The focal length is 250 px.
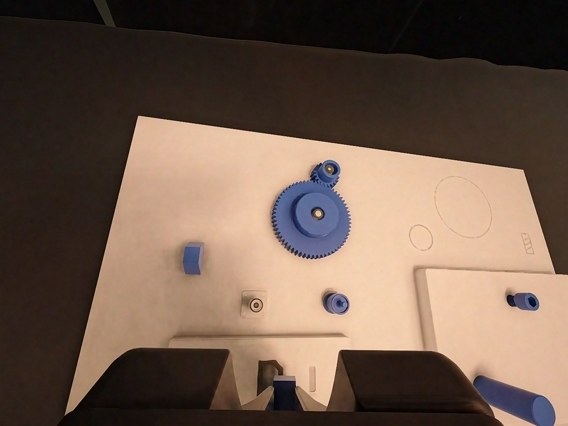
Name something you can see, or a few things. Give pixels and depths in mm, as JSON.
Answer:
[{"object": "small blue cylinder", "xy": [335, 300], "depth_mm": 171}, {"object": "blue peg", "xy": [530, 412], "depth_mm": 139}, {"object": "small blue block", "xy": [190, 254], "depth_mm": 149}]

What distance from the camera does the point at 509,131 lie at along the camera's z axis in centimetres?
29.1

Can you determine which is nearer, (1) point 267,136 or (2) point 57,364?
(2) point 57,364

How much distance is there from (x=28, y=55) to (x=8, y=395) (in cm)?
23.6

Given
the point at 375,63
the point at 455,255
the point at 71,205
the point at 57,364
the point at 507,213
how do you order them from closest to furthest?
1. the point at 57,364
2. the point at 71,205
3. the point at 455,255
4. the point at 507,213
5. the point at 375,63

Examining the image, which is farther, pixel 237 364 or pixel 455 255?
pixel 455 255

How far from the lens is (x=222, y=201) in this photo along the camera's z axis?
190 millimetres

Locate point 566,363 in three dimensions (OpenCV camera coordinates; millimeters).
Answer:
(219, 117, 192)

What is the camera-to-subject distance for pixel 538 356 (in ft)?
0.619

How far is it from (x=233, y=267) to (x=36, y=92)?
0.668ft

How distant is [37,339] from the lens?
148 millimetres

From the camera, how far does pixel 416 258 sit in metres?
0.209

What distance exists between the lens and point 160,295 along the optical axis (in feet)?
0.533

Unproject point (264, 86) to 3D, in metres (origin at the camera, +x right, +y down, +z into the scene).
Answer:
(-0.018, -0.121, 0.236)

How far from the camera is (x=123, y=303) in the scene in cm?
15.7

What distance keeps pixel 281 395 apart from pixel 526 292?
21.7cm

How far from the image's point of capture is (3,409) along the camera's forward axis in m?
0.136

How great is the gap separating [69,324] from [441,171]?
1.055ft
